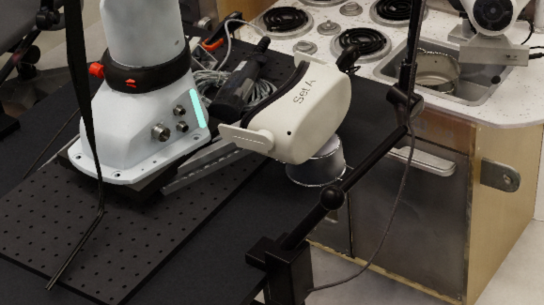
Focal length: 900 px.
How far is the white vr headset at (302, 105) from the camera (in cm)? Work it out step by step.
True size ≈ 17.9 cm
Opposite edges: (254, 151), (339, 70)
Size in the image = sqrt((339 - 254)^2 + (151 - 70)^2) = 117 px
Distance from the camera = focal length * true size / size in the image = 900 * 17.9 / 117 = 137.7 cm
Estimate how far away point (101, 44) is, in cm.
310.1
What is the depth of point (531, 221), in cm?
233.5
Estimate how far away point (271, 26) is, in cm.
201.7
